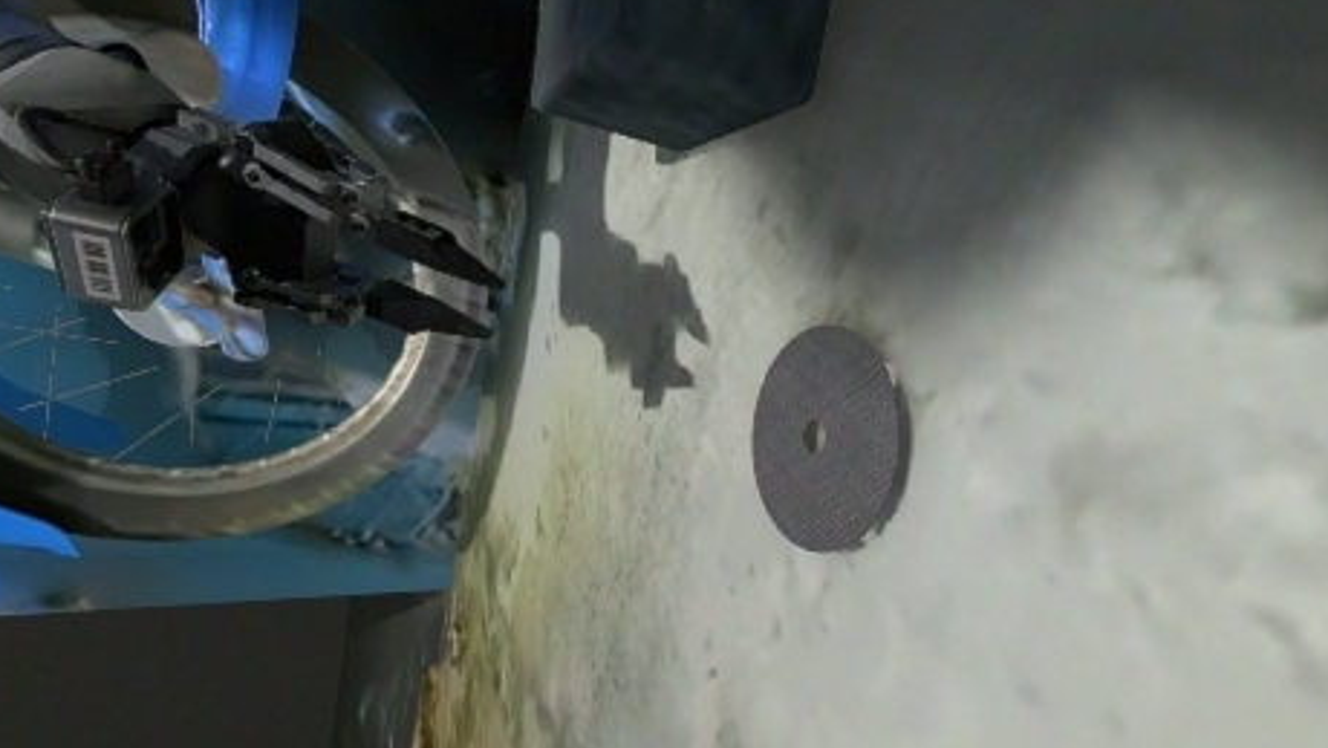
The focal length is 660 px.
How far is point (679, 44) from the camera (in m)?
0.307
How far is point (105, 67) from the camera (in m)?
0.291
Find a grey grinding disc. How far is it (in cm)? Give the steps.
Location: (850, 411)
Endpoints: (825, 324), (825, 554)
Span in the image = 554 - 324 = 230 px
Actual span: about 10.5 cm
Distance from the camera = focal length * actual span / span in the image = 660 * 10.5 / 230 = 30.1 cm
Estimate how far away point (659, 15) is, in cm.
29.9
